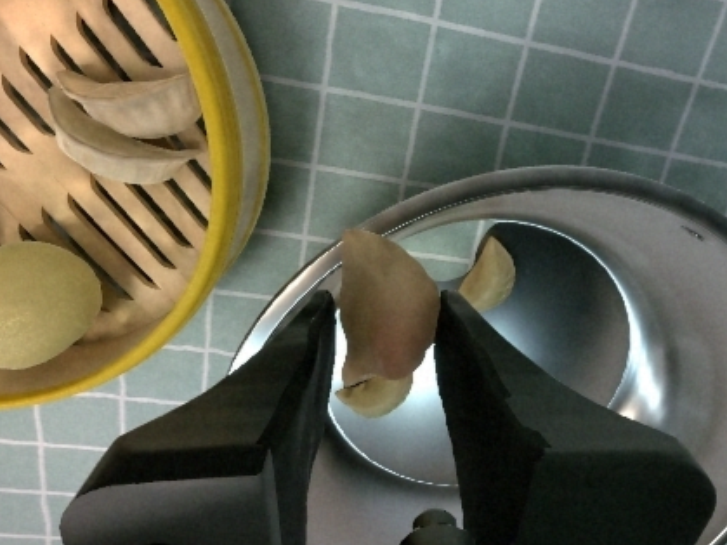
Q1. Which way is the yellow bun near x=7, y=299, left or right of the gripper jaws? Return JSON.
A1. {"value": "left"}

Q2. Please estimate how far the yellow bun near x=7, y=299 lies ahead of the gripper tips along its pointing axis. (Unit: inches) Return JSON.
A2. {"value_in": 1.6}

